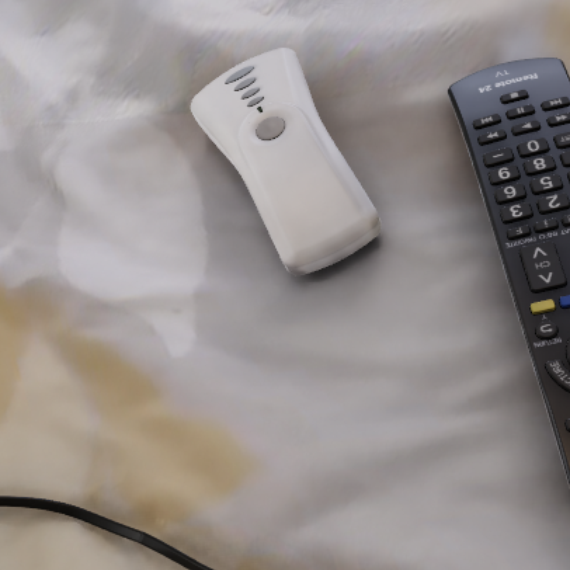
For the white remote control @ (x=289, y=193), the width is 1.8 inches.
